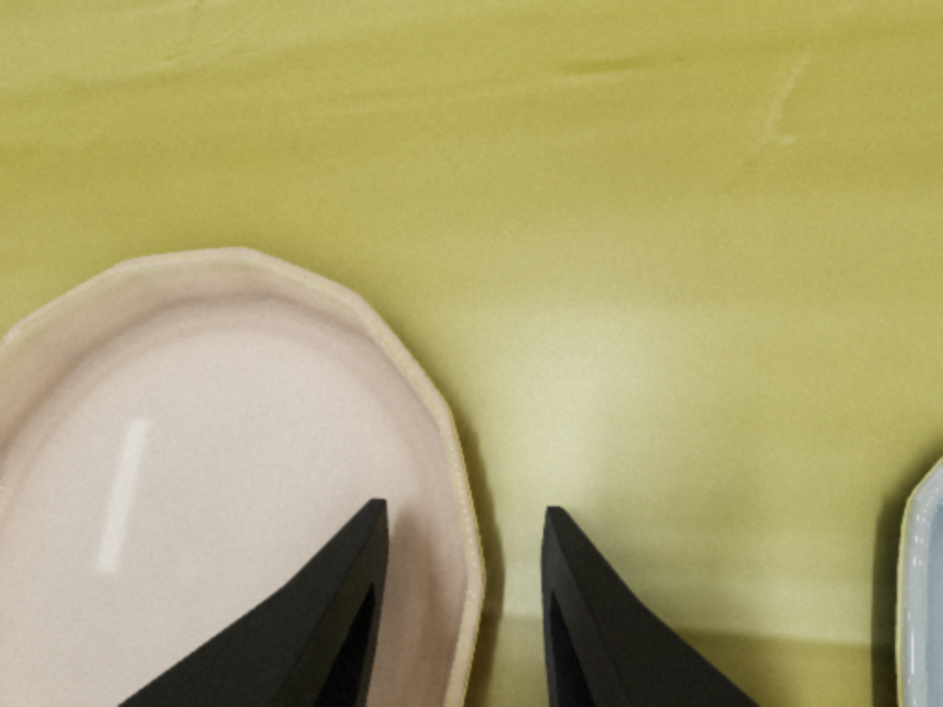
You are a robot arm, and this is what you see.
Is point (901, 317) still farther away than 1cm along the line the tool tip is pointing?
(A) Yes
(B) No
A
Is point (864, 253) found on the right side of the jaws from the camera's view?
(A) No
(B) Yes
B
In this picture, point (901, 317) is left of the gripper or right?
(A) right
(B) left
A
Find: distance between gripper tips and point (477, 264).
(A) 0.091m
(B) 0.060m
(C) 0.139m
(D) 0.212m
B
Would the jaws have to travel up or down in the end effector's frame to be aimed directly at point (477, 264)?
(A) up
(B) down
A
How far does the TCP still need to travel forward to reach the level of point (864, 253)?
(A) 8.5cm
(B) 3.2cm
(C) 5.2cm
B
